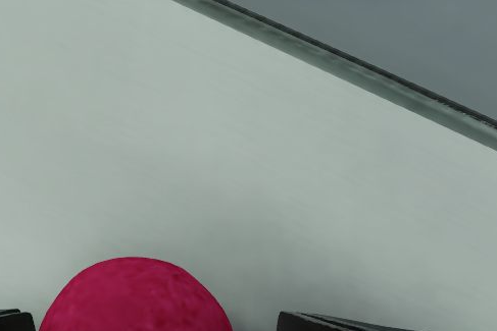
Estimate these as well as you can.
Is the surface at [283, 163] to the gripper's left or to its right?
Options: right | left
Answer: right
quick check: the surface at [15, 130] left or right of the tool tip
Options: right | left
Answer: left
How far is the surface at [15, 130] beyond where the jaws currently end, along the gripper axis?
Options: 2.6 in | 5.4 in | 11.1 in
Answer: 2.6 in
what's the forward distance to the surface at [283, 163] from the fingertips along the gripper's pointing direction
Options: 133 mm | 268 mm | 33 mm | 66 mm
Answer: 66 mm
